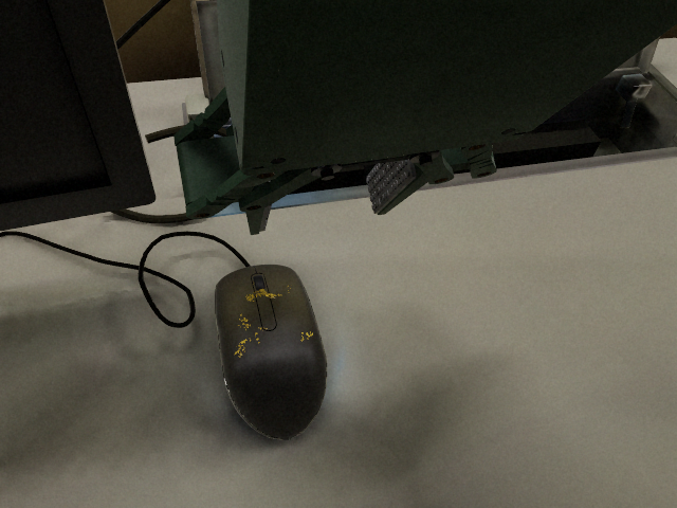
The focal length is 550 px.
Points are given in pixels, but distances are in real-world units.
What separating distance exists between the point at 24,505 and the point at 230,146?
0.222 metres

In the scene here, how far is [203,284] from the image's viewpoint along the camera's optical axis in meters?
0.378

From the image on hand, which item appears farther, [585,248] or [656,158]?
[656,158]

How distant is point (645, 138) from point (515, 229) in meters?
0.287

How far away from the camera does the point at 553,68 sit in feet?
0.416

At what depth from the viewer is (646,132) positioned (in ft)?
1.974

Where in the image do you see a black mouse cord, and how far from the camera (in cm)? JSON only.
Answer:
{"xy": [145, 292], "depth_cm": 33.8}

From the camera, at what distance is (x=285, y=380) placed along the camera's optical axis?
0.996 feet

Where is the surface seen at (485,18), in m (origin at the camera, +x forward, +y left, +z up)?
(0.098, -0.026, 0.042)

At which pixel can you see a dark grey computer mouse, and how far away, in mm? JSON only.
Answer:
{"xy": [280, 369], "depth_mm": 305}

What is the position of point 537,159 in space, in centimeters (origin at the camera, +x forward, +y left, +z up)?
(60.1, -21.9, 10.4)

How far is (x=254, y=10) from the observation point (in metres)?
0.082

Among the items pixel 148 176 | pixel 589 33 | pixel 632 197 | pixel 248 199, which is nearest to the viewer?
pixel 589 33

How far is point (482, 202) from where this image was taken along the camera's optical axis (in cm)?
44.7

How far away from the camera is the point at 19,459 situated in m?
0.297

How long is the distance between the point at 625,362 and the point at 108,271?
1.162 feet

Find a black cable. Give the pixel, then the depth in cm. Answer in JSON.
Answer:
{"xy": [134, 26], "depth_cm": 39.5}

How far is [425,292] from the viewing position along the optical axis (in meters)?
0.385

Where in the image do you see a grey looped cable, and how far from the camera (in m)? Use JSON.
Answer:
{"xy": [170, 217], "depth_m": 0.406}

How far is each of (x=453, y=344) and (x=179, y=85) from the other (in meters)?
0.356

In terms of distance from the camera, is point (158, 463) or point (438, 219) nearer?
point (158, 463)
